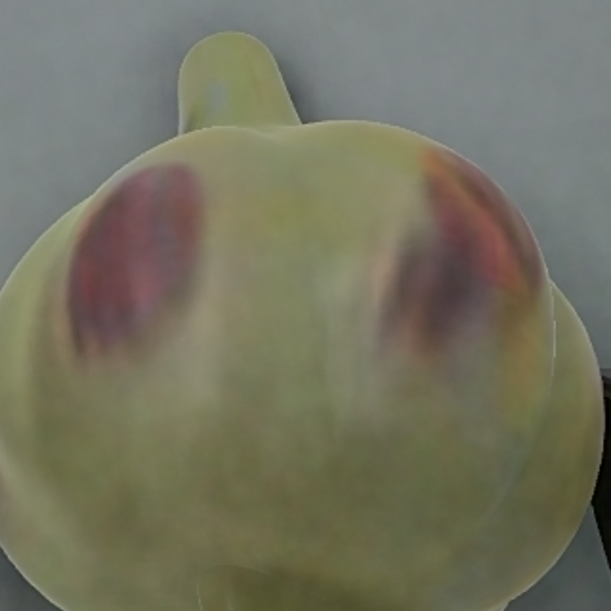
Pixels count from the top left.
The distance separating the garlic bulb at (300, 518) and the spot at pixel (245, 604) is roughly 0.9cm.
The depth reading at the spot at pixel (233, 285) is 8.6cm.
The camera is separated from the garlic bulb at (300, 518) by 8.9cm.
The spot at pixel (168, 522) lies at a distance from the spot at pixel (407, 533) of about 2.0cm.
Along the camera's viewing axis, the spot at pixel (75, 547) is 9.4cm out.
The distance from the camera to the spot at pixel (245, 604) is 9.1cm.
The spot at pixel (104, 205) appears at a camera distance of 9.4cm.
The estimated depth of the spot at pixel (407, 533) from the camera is 9.1cm.
